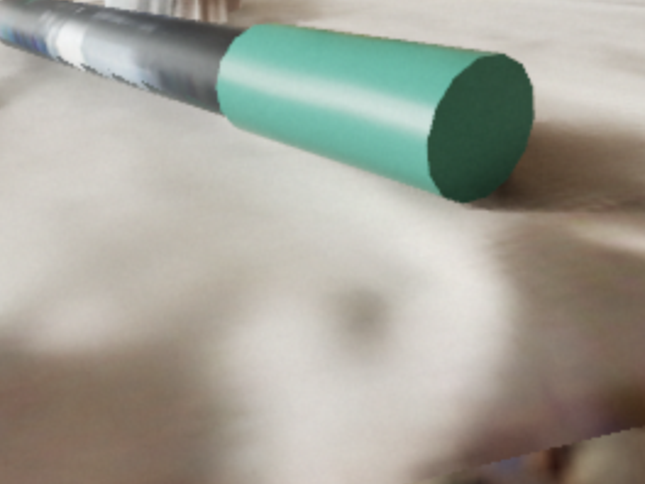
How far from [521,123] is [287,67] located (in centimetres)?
2.7

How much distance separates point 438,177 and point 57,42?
9.4 cm

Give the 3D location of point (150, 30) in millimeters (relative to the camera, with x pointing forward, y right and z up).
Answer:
(126, -27, 33)

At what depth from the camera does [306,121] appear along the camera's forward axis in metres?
0.096

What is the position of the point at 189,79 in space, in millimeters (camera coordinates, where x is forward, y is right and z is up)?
(116, -19, 23)

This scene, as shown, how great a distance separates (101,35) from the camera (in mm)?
136

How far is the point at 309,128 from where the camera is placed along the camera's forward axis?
9.6 cm

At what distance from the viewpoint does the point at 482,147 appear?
8.8 cm

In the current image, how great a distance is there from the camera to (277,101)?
0.099m

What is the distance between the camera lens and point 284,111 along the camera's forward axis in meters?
0.099

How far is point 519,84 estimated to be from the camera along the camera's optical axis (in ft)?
0.290

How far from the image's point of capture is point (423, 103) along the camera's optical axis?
8.3 centimetres

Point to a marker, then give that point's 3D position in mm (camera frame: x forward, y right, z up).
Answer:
(84, 35), at (141, -42, 37)
